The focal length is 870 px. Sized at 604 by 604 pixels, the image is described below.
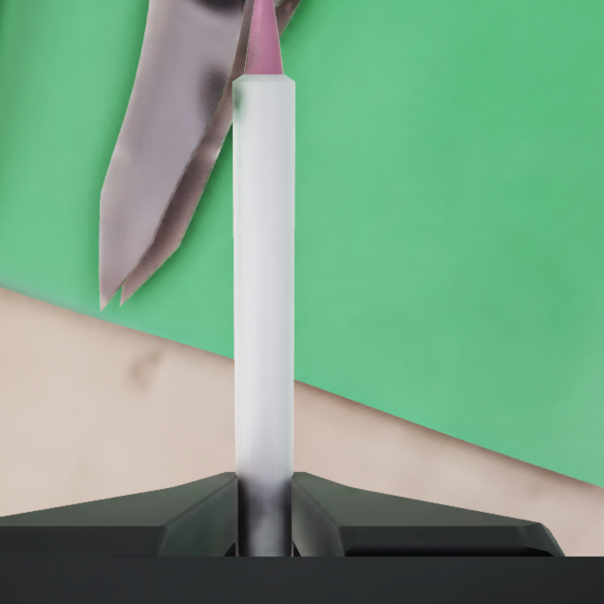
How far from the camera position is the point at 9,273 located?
0.224m

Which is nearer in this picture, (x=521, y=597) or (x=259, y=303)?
(x=521, y=597)

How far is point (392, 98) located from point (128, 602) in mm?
148

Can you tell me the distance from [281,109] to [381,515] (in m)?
0.065

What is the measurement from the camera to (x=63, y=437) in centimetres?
25.2

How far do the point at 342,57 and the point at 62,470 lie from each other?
5.77 inches

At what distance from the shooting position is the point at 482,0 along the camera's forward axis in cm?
18.3

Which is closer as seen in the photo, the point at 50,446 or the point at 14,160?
the point at 14,160

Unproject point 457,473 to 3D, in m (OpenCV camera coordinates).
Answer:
(0.043, 0.047, 0.241)

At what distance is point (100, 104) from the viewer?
202 millimetres

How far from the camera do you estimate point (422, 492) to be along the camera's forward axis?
0.245 metres

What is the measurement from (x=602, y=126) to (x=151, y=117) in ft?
0.322

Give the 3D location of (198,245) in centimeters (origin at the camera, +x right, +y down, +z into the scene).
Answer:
(-2.5, -1.4, 21.4)

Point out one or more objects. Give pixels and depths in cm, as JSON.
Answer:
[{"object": "white marker pen", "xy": [264, 494], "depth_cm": 13.8}]

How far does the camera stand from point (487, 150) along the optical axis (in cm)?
19.6

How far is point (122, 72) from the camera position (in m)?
0.198

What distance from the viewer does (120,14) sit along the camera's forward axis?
193 millimetres

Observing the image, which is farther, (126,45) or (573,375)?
(573,375)
